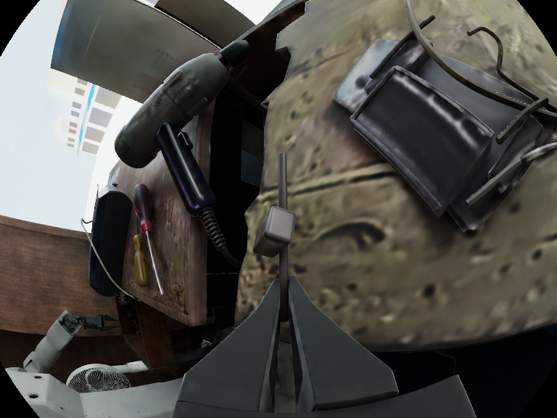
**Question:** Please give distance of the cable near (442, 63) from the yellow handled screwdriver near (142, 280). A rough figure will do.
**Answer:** 43 cm

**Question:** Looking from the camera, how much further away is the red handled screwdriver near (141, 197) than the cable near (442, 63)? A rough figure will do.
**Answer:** 24 cm

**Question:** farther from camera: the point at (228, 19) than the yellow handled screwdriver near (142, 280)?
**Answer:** Yes

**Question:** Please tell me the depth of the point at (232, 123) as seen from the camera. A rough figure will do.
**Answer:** 38 cm

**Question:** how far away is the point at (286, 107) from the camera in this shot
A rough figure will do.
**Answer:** 19 cm

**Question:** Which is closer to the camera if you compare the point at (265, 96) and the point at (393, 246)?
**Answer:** The point at (393, 246)

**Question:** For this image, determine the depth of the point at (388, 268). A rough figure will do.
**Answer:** 12 cm

